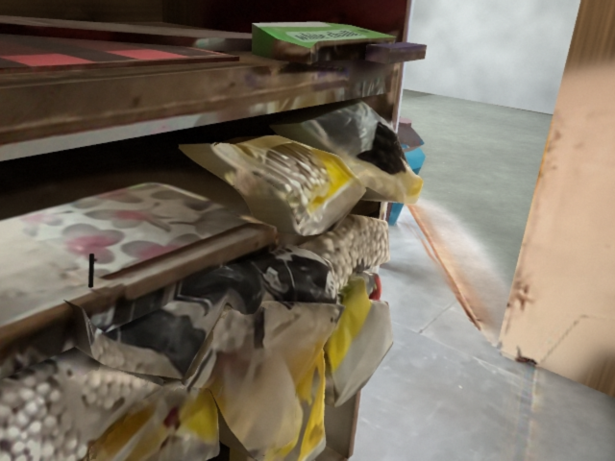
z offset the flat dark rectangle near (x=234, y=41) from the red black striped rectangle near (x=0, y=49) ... 109 mm
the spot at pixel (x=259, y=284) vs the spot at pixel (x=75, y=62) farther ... the spot at pixel (x=259, y=284)
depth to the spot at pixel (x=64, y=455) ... 360 mm
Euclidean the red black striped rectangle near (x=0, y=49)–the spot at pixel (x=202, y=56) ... 142 mm
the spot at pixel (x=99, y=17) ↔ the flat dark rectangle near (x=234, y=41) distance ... 318 mm
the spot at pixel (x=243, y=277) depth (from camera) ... 455 mm
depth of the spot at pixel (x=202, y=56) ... 437 mm
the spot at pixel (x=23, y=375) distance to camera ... 347 mm
